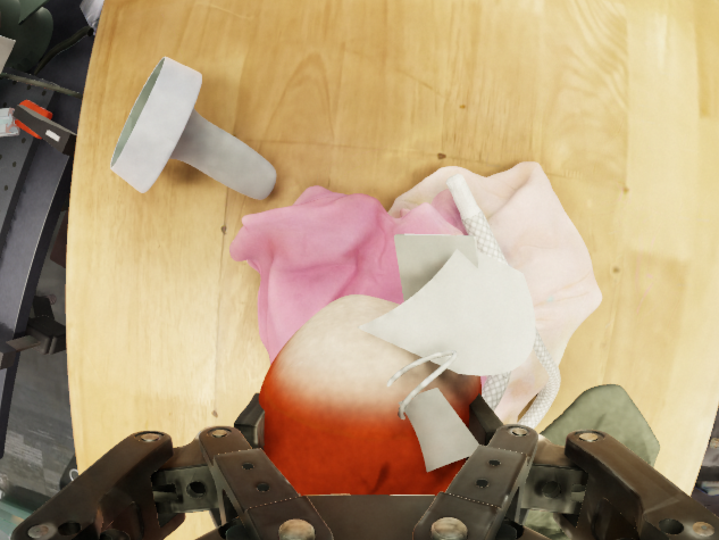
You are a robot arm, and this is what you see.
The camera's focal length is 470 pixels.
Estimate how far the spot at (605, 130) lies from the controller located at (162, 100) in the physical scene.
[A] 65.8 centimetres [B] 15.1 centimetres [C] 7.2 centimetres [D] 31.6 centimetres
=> D
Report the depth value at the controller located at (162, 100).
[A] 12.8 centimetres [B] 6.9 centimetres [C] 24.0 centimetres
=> C
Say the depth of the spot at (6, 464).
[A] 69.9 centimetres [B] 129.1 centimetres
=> B
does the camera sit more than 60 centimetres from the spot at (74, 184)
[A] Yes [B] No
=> B
